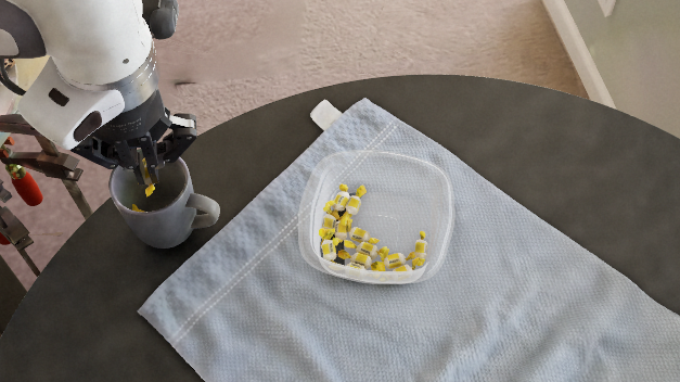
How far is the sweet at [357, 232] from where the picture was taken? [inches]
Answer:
42.7
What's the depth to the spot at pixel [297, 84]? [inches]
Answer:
84.4
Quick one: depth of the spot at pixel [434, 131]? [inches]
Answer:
46.4
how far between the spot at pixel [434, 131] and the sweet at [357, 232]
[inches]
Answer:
7.4
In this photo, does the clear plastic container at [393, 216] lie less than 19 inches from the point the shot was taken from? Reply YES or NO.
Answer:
NO.
